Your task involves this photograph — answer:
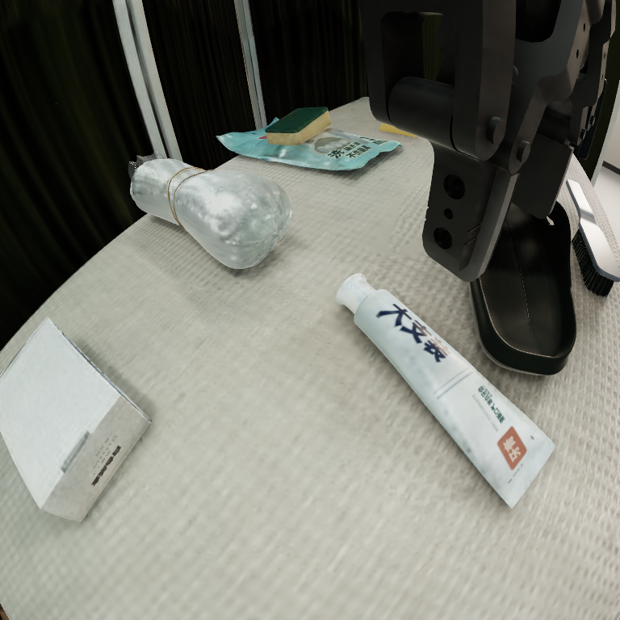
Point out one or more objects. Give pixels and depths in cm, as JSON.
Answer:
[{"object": "white toothpaste tube", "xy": [441, 383], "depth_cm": 16.3}, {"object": "blue-grey brush", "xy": [593, 246], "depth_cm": 22.0}, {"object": "light blue sponge packet", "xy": [341, 144], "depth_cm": 40.2}, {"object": "white box", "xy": [77, 454], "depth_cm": 12.5}]

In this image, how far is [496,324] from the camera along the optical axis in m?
0.195

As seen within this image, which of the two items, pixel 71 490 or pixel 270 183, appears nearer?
pixel 71 490

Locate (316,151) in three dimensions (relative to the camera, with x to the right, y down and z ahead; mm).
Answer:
(10, -228, 402)

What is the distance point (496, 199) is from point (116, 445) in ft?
0.717

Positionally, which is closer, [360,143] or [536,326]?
[536,326]

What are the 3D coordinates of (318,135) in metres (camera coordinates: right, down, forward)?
(0.013, -0.276, 0.434)

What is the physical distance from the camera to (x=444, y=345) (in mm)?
178

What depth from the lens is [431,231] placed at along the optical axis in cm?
7.9

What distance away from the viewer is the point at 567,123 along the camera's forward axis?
75 millimetres

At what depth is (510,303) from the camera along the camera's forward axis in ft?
0.683

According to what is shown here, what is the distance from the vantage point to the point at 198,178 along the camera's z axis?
0.235 m

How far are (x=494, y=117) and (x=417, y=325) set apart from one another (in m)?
0.157

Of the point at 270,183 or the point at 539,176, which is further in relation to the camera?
the point at 270,183

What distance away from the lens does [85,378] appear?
0.517 ft

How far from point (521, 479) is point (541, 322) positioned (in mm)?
120

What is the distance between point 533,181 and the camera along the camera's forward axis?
0.102 metres

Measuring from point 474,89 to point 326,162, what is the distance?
1.290ft
